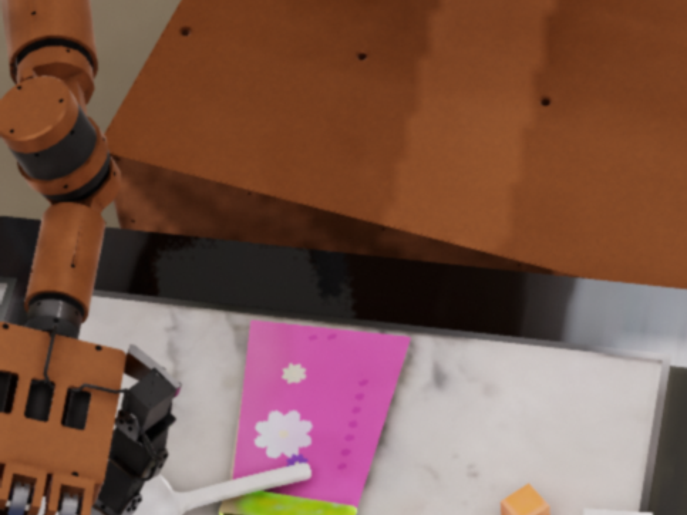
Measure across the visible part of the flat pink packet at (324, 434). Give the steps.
Real size ≈ 12.0 cm
Edge pixels: (237, 420), (376, 443)
Apparent size = √((376 − 237)² + (443 − 420)²) = 141 px
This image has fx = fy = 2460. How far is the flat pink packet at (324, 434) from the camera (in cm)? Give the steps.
Distance from the camera = focal length × real size ÷ apparent size = 2460 × 12.0 ÷ 141 = 209.4 cm
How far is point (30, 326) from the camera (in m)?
1.90
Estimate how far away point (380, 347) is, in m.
2.10
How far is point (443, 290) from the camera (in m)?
2.15
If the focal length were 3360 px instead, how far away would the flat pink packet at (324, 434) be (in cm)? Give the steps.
Distance from the camera = focal length × real size ÷ apparent size = 3360 × 12.0 ÷ 141 = 286.0 cm
